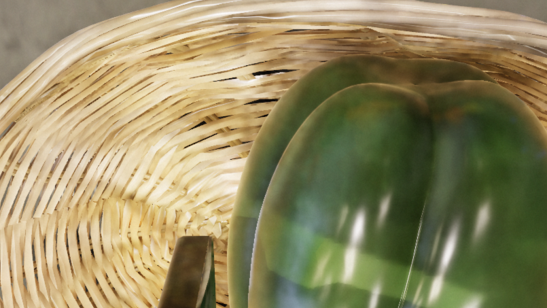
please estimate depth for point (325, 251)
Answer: 16.6 cm
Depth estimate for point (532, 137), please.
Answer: 17.1 cm
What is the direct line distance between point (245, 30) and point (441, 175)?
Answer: 5.5 cm
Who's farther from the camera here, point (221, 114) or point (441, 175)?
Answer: Point (221, 114)
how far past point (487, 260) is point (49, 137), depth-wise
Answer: 4.1 cm
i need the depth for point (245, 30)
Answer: 18.6 cm
